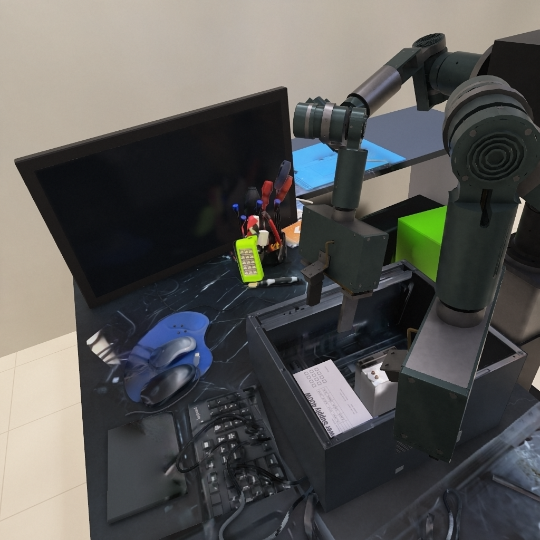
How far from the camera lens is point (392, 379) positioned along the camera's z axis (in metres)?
0.381

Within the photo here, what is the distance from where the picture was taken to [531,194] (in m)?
0.267

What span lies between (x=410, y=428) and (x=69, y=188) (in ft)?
3.075

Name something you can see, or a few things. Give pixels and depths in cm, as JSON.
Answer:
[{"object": "black mouse", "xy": [151, 397], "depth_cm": 86.3}, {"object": "lime green led light", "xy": [247, 270], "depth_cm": 115.4}, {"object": "dark gray slab", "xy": [138, 471], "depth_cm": 74.3}]

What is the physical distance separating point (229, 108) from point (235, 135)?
2.95 inches

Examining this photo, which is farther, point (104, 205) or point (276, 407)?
point (104, 205)

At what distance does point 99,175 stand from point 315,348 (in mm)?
664

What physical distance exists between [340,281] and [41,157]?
0.743 m

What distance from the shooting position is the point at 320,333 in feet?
2.905

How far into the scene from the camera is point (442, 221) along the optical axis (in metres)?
1.891

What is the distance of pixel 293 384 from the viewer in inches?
24.81

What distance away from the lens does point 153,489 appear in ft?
2.340

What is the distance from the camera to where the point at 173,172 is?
1.084 m

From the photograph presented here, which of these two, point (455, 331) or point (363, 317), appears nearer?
point (455, 331)

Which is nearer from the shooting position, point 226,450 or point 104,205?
point 226,450

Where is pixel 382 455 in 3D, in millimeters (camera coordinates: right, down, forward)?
(172, 285, 619)

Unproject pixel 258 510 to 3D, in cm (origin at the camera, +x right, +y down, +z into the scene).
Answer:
(-1.8, 39.0, 65.6)

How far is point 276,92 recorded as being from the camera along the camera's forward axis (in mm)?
1132
